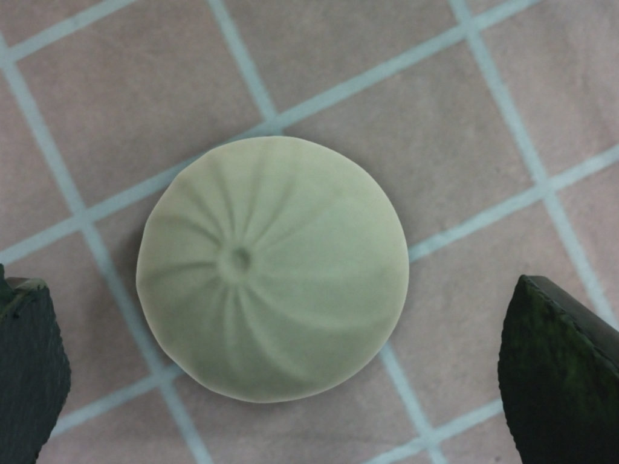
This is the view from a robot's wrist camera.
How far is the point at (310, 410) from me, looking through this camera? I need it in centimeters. 13.4 cm
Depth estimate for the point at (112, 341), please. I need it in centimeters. 13.4 cm
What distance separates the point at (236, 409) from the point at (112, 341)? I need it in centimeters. 3.1 cm
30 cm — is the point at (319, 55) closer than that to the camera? yes
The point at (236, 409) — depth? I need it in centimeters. 13.4 cm
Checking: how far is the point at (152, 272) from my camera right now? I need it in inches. 4.1 in
